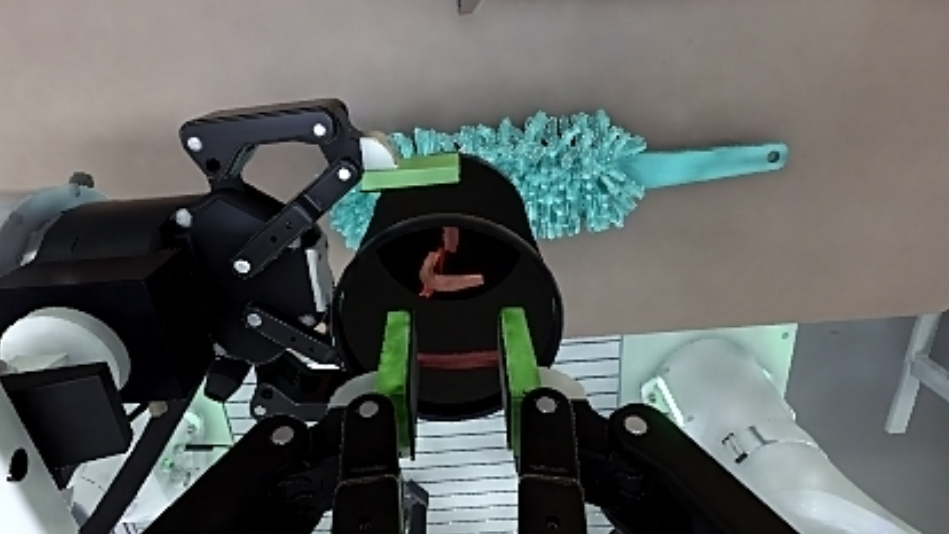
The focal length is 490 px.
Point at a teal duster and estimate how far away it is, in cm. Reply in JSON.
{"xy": [585, 173], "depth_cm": 38.7}
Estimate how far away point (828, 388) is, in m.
1.610
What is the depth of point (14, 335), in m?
0.160
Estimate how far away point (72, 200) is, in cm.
21.6
